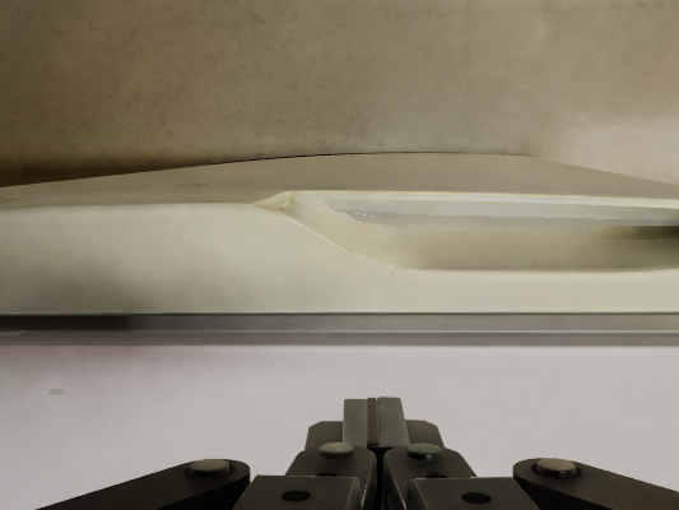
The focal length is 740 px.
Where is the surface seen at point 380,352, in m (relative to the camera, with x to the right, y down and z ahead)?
(0.014, 0.033, 0.254)

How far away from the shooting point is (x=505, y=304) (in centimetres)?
24.6

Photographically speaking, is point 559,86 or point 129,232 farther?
point 559,86

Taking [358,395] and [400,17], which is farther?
[400,17]

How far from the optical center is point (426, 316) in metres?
0.26

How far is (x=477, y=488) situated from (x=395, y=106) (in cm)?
101.0

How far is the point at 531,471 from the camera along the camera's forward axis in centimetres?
10.5

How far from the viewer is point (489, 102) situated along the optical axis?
104.3 centimetres

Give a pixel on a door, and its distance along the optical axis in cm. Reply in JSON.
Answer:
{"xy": [450, 264], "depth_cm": 25.7}

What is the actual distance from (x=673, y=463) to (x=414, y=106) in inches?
33.89

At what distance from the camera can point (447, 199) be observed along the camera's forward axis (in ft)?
0.87

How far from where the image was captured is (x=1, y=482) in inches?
11.13

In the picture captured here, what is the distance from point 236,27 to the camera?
3.536 ft

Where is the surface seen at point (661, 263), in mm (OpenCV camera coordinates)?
(108, 3, 246)

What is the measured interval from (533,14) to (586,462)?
0.89 metres

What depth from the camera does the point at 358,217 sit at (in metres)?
0.28

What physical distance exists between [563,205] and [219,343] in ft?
0.43

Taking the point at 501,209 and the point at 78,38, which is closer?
the point at 501,209
